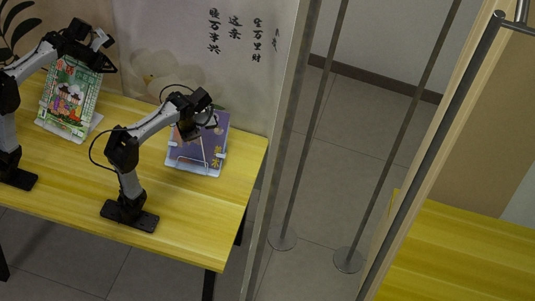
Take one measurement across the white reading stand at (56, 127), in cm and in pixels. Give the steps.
Physical span ≈ 20.4 cm
Edge pixels: (36, 118), (83, 140)
Span in the image = √((83 − 36)² + (140 − 118)²) = 52 px
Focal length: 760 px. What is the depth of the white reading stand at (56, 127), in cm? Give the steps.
Depth = focal length × physical span ÷ span in the image = 760 × 20.4 ÷ 52 = 298.2 cm
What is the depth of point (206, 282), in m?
2.72
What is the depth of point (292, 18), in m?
2.29
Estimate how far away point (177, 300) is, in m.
3.27
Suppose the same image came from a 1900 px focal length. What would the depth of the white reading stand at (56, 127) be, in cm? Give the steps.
Depth = focal length × physical span ÷ span in the image = 1900 × 20.4 ÷ 52 = 745.4 cm
